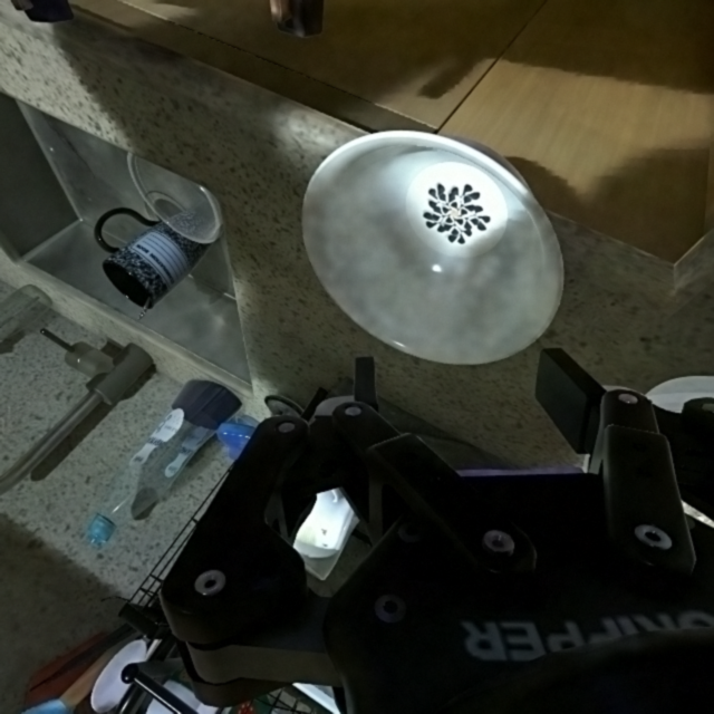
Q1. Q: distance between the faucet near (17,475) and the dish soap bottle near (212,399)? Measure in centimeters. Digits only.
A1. 30.6

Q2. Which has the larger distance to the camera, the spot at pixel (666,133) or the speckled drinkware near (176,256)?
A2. speckled drinkware near (176,256)

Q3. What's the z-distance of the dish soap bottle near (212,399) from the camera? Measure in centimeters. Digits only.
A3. 69.8

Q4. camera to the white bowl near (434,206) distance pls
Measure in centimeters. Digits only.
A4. 27.2

